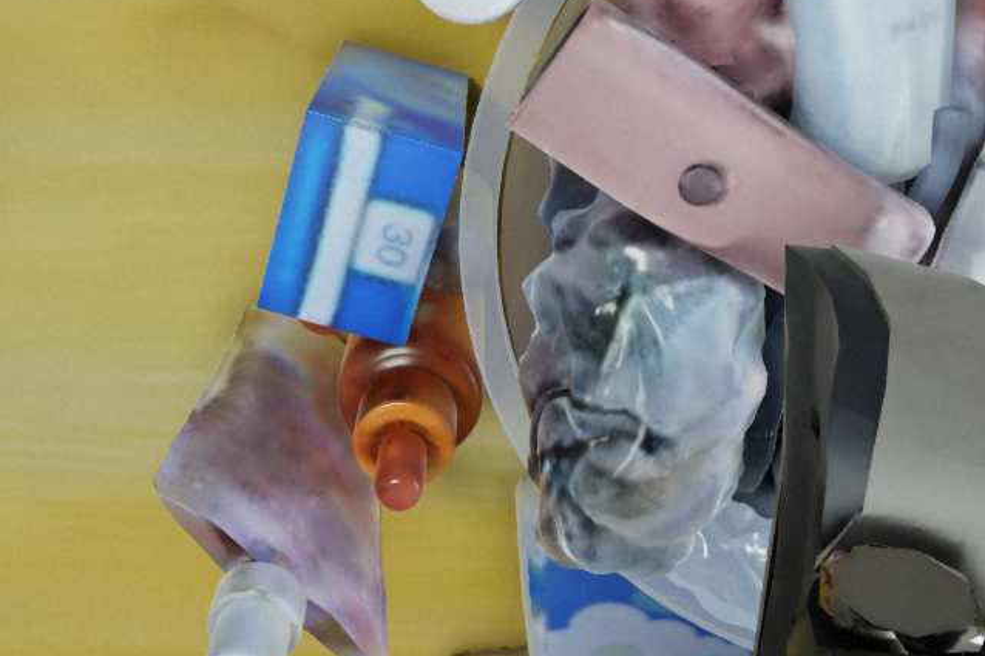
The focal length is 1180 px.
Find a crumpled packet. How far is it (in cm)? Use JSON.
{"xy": [635, 377], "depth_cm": 24.6}
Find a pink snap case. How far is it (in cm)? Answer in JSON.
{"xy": [729, 196], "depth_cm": 23.6}
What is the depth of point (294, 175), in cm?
26.5
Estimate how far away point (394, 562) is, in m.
0.383
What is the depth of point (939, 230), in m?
0.260
